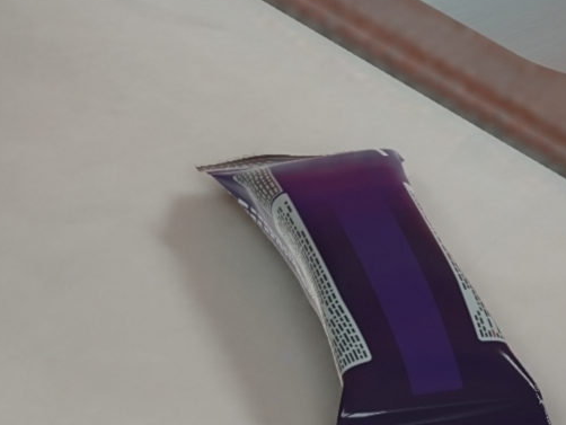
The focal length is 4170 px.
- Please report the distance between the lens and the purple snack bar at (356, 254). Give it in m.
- about 0.950 metres
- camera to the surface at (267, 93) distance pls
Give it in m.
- about 1.078 metres
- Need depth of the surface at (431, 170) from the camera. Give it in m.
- about 1.041 metres
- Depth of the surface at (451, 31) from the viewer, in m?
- about 1.102 metres
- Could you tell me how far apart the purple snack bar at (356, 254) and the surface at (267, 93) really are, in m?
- about 0.136 metres
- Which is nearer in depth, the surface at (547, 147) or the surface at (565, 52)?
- the surface at (547, 147)
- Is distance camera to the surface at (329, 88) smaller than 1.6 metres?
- yes
